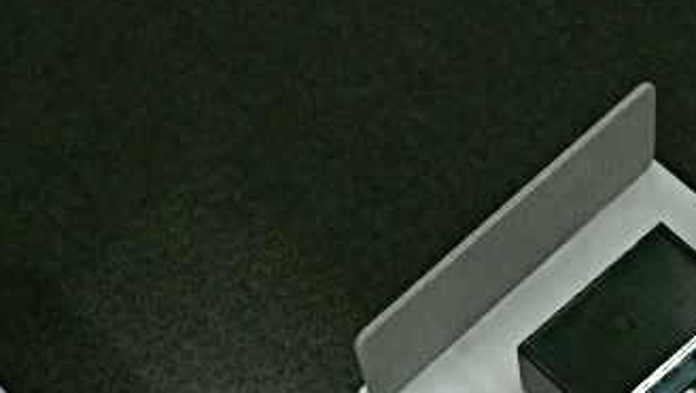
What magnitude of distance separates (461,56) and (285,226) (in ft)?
2.03

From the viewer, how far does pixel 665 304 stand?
3.63m

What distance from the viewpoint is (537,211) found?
12.233 ft

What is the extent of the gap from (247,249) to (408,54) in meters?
0.65

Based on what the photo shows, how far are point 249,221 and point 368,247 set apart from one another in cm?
29.8

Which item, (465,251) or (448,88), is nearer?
(465,251)

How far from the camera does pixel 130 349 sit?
4596 millimetres

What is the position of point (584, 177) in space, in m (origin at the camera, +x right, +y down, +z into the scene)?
(0.449, -0.036, 3.783)

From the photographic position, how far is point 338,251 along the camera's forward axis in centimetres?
465.2

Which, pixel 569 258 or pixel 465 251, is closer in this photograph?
pixel 465 251

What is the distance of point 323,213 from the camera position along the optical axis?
15.440ft

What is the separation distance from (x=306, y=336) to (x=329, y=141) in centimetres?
52.1

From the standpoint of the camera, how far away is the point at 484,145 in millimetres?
4741

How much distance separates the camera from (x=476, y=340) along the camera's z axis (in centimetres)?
386.4

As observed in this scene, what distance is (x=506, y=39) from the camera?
4.88m

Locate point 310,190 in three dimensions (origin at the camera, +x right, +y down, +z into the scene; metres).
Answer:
(-0.089, -0.015, 4.741)

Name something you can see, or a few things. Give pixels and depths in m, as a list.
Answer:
- black toaster oven (635, 317): 3.621 m

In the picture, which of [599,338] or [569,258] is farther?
[569,258]
